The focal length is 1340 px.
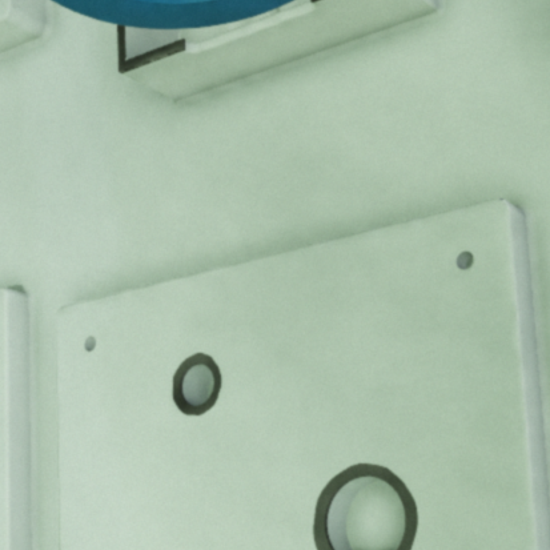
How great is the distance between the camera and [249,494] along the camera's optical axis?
10.29 inches

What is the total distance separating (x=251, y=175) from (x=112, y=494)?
74 millimetres

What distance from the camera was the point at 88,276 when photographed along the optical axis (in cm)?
31.0

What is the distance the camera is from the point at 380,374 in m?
0.251

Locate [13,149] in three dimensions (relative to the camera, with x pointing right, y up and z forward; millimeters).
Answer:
(-65, 31, 332)

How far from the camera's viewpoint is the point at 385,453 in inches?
9.71

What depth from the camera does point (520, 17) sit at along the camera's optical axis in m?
0.261

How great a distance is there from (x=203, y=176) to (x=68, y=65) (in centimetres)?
5.4

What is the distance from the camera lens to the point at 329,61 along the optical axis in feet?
0.932

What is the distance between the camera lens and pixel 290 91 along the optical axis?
0.288 meters

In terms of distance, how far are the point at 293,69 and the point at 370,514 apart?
0.096 metres

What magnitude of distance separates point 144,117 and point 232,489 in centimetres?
9.3

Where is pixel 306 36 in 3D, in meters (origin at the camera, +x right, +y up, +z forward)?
(0.006, 0.048, 0.278)

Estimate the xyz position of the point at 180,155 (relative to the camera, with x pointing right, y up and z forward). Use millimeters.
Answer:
(-21, 27, 302)

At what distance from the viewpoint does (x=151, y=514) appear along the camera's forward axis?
274 mm

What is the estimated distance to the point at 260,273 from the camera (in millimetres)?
271
